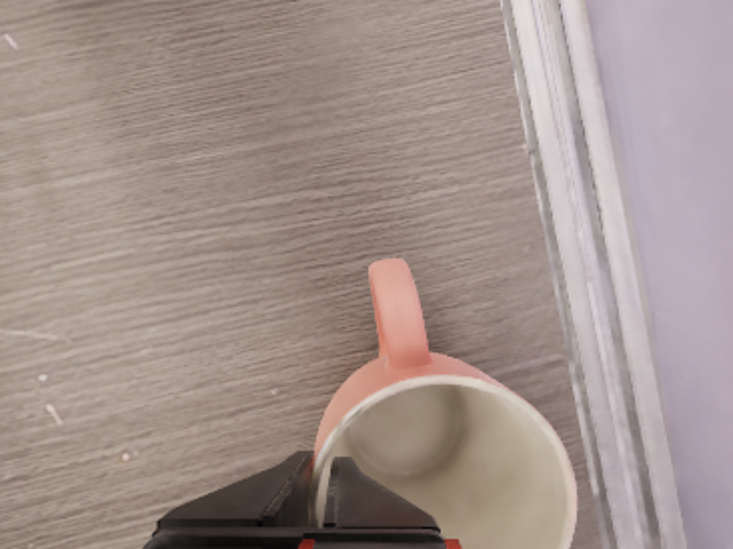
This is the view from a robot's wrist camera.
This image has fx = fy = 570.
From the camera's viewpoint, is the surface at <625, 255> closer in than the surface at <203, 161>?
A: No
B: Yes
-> A
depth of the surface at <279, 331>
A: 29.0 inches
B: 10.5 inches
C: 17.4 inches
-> B
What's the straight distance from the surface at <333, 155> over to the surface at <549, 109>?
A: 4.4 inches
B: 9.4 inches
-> A
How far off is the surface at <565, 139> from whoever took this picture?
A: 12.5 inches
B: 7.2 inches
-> A
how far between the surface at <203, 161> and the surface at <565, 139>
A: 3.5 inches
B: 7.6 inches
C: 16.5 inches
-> B
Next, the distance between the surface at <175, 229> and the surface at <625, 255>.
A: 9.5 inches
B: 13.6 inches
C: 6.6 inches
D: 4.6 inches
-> A
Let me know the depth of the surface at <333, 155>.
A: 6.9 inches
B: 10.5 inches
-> B
